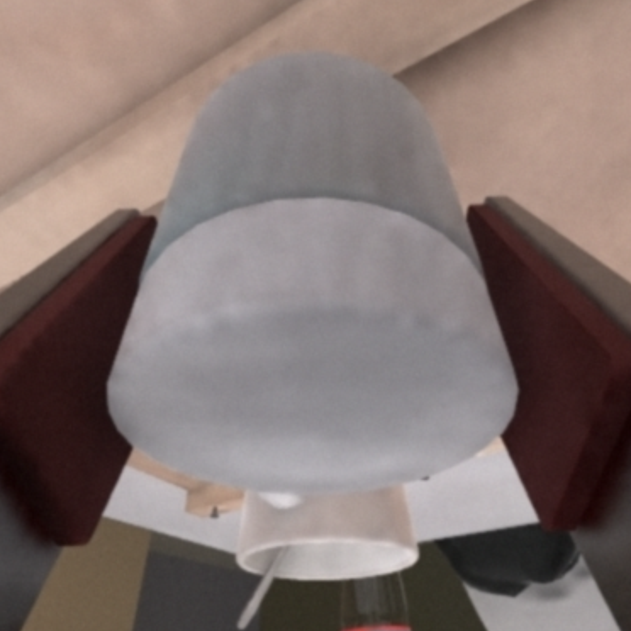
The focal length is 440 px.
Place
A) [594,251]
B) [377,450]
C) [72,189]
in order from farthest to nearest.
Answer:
[594,251] → [72,189] → [377,450]

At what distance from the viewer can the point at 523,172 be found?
0.157 metres

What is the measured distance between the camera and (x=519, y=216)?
0.061m

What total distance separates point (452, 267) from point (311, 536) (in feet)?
0.562

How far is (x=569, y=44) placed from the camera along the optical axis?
0.414 ft

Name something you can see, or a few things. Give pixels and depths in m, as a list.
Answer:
- small jar (358, 111): 0.058 m

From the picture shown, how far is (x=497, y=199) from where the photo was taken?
0.224 ft

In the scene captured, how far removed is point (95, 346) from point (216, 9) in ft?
0.353

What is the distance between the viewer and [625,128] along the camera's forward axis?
0.145 m

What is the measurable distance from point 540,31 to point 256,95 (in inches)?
4.13

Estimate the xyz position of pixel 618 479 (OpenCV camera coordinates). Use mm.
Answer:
(27, 15, 38)

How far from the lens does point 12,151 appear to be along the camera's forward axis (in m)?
0.149

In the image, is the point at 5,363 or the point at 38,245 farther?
the point at 38,245

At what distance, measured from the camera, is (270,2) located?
118 mm

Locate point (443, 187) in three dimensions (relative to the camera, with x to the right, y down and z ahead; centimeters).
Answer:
(1.7, -1.6, 5.8)

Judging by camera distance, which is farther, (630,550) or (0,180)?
(0,180)

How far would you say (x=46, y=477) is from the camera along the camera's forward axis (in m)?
0.042

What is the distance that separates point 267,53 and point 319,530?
0.569ft
